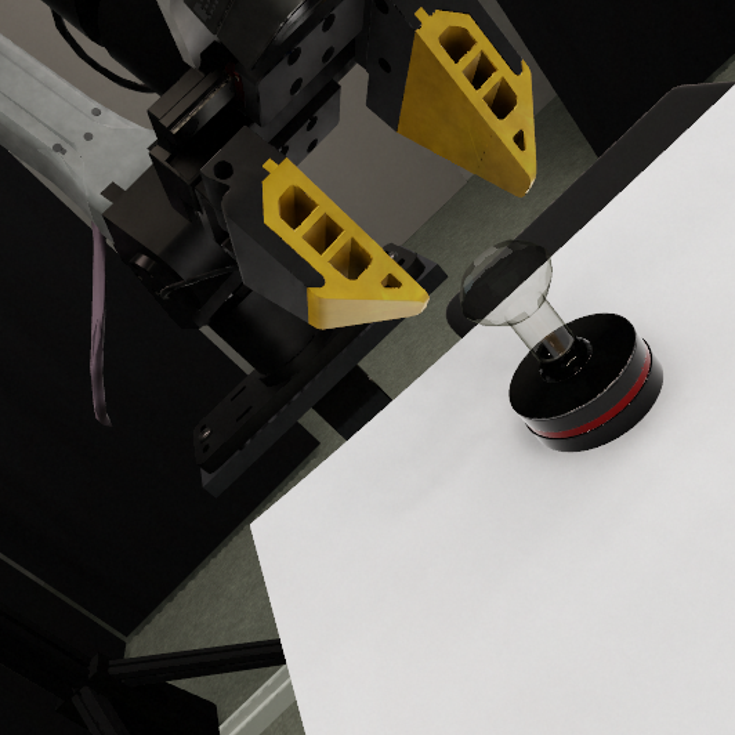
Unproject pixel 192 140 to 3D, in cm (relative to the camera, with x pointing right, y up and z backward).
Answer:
(-5.7, 7.4, -24.0)

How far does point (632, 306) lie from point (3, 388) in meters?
1.748

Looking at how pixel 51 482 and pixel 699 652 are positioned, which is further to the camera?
pixel 51 482

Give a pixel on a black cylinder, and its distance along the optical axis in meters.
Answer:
[630,411], 0.248 meters

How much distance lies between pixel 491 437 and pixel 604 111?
6.279ft

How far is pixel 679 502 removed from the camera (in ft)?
0.710

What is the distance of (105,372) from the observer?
179.5cm

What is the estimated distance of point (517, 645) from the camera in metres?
0.217

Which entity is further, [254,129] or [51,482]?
[51,482]

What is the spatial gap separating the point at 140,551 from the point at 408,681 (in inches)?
73.63

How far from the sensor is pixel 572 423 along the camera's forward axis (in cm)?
25.0

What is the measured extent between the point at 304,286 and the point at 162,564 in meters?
1.926

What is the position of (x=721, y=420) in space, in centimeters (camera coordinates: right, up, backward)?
(11.1, -1.7, -22.8)

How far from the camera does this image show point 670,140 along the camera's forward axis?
30.08 inches

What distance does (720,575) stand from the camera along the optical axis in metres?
0.191

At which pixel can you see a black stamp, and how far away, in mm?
(558, 365), 258 mm

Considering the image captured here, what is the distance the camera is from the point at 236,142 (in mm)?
216

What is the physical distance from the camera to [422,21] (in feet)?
0.755

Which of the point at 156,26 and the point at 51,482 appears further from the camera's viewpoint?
the point at 51,482
